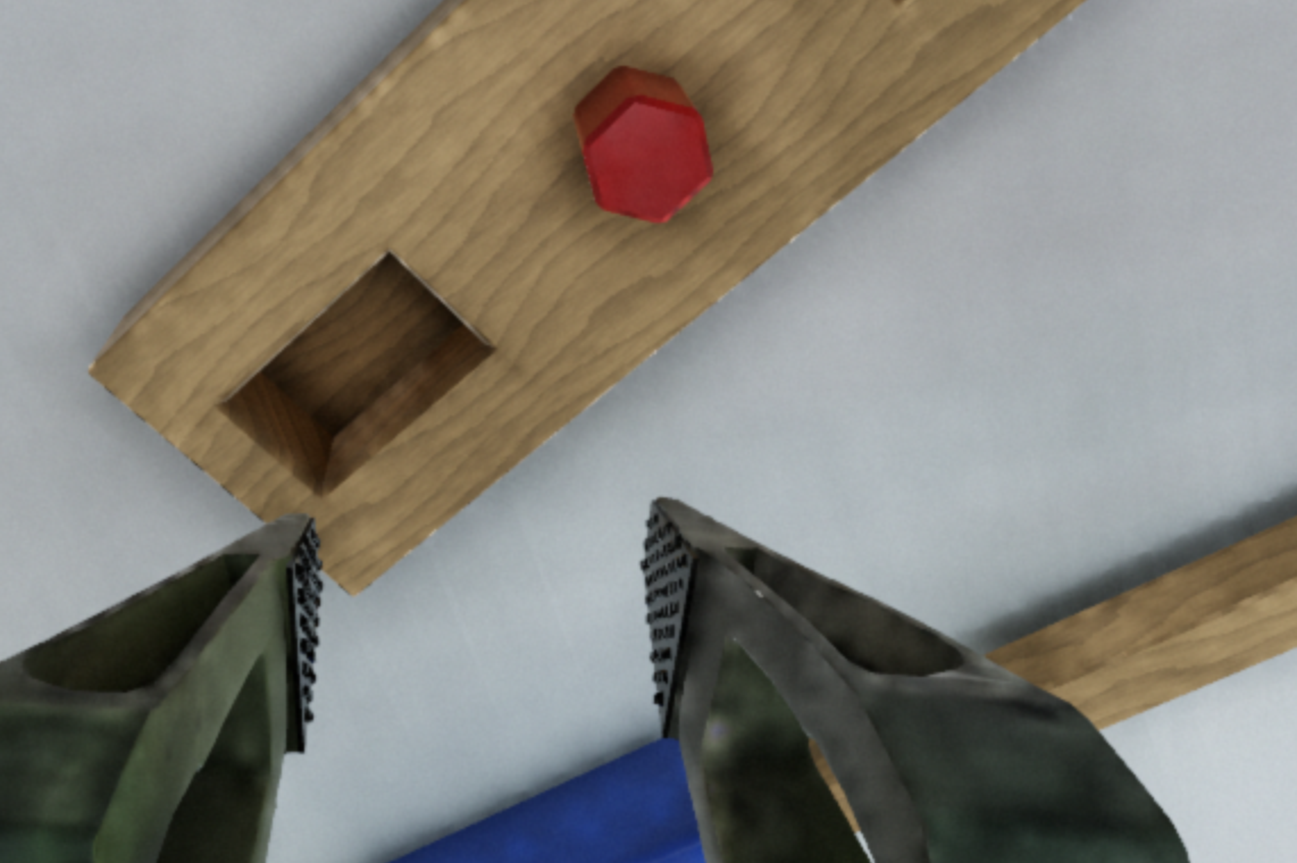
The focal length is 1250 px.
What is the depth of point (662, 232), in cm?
20.1
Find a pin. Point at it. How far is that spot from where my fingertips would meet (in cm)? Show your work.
Where the fingertips would meet: pixel (482, 545), depth: about 16.0 cm
Pin: pixel (643, 178), depth: about 17.5 cm
Ahead = object depth - fingertip depth = 17.5 - 16.0 = 1.5 cm
Right of the fingertips: about 2.3 cm
Down from the fingertips: about -4.9 cm
Distance = sqrt(ahead^2 + right^2 + down^2) = sqrt(1.5^2 + 2.3^2 + (-4.9)^2) = 5.6 cm
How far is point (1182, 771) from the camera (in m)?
0.282
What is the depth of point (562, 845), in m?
0.264
